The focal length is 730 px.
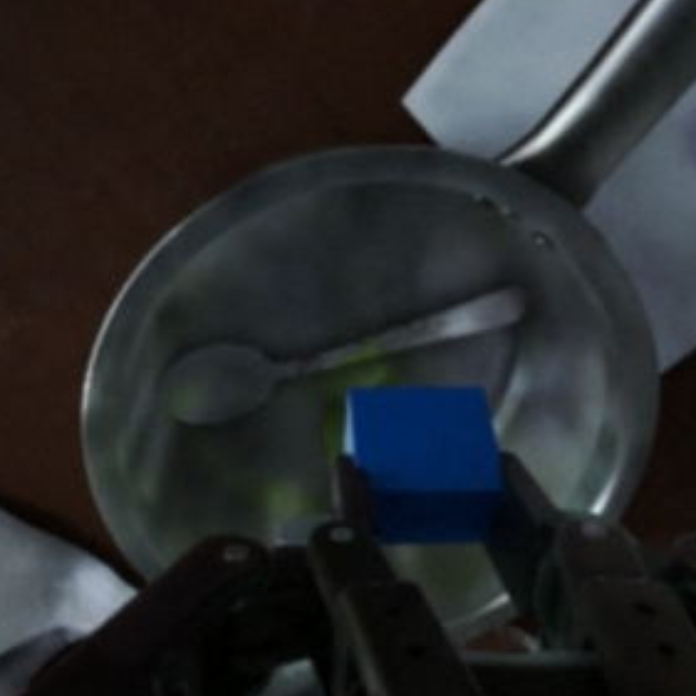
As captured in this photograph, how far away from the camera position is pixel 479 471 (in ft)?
0.51

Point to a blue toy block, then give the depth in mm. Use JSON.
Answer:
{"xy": [456, 464], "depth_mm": 156}

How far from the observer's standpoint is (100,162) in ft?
0.79

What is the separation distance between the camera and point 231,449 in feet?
0.91

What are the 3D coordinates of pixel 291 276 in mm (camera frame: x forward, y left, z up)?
(257, 20, 20)

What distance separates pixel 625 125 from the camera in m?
0.17

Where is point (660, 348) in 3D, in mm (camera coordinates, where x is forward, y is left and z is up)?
(283, -115, -4)

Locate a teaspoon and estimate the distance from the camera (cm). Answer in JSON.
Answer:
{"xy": [184, 395], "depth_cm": 26.1}

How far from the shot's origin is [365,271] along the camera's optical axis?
25.9 cm

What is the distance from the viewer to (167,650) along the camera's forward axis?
0.292 feet

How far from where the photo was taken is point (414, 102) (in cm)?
24.2

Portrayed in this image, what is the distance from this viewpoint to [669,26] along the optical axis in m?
0.16
